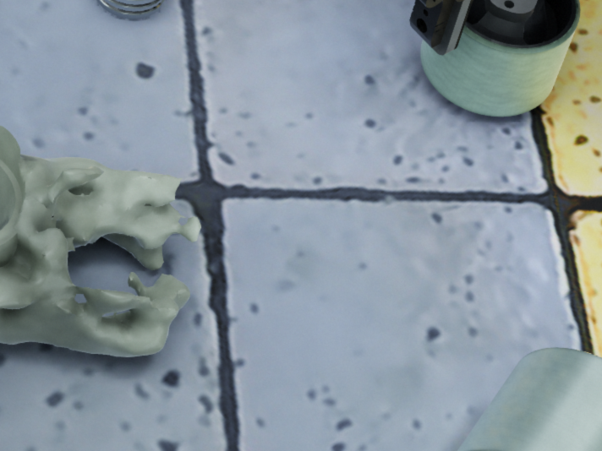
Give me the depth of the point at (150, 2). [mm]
Roughly 1061 mm
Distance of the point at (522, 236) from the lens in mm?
Roughly 1033 mm
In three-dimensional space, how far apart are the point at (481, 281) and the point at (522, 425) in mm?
Roughly 130 mm
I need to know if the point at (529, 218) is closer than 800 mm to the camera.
No
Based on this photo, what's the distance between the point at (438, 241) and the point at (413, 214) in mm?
Roughly 17 mm
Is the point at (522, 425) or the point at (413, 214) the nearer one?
The point at (522, 425)
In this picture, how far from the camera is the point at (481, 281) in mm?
Roughly 1015 mm
